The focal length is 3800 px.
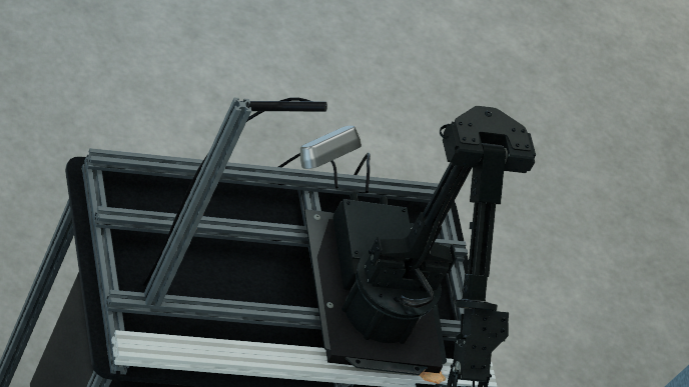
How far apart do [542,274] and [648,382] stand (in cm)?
23.6

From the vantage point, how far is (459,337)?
4412 millimetres

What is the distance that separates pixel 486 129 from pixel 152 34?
152.3 centimetres

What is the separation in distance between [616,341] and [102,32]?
0.916 meters

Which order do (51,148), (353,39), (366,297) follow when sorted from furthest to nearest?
(353,39) > (51,148) > (366,297)

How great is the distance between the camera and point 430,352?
15.346ft

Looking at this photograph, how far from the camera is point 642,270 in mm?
5875

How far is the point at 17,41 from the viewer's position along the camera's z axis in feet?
18.884

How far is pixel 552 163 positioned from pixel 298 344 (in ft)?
4.428

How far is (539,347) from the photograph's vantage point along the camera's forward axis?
5.698 m

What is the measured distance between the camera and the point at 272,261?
4765 millimetres

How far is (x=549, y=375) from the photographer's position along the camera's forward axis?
18.595ft

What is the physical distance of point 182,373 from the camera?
4598mm

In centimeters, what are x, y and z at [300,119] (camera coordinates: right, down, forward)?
(-6.7, -11.4, 584.5)

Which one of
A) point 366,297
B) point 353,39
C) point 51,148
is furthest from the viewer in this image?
point 353,39

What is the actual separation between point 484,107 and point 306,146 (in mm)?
227

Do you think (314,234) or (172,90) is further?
(172,90)

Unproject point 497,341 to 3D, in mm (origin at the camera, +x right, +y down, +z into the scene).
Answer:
(176, 171, 4395)

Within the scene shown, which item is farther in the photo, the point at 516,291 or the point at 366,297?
the point at 516,291

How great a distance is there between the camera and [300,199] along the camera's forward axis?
484.3 centimetres

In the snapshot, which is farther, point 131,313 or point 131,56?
point 131,56

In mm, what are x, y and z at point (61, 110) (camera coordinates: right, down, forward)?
(-424, -125, 5693)

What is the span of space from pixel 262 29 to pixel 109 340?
1434 mm
